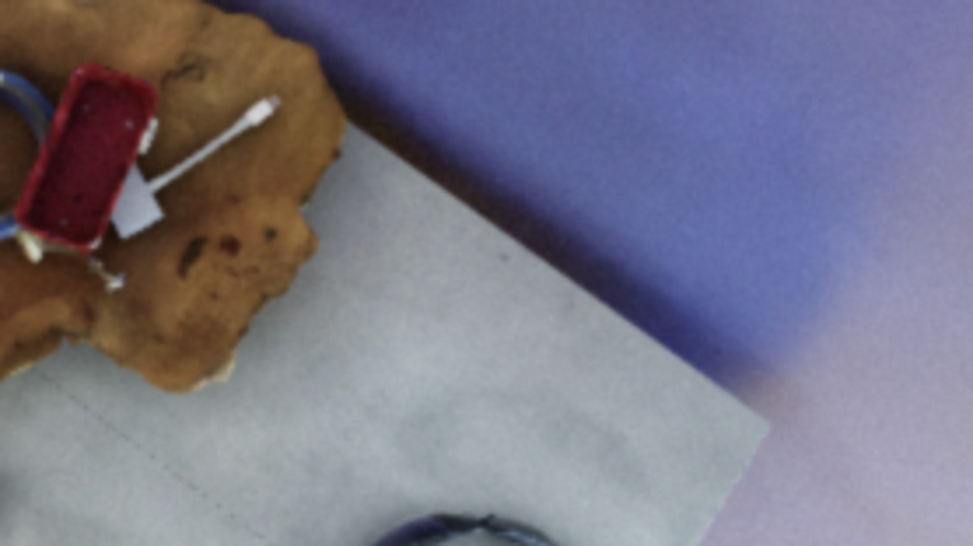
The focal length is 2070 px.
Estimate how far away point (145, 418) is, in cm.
113.6
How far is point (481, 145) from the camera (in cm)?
118.4
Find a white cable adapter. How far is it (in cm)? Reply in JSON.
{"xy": [131, 201], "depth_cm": 115.3}
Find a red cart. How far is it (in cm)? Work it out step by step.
Position in the image: (110, 138)
Edges: (67, 254), (106, 67)
Apparent span = √((106 - 67)² + (254 - 67)²) = 191 px
True span ≈ 10.8 cm
Distance = focal length × true span / apparent span = 2070 × 10.8 / 191 = 117.0 cm
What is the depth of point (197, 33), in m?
1.18
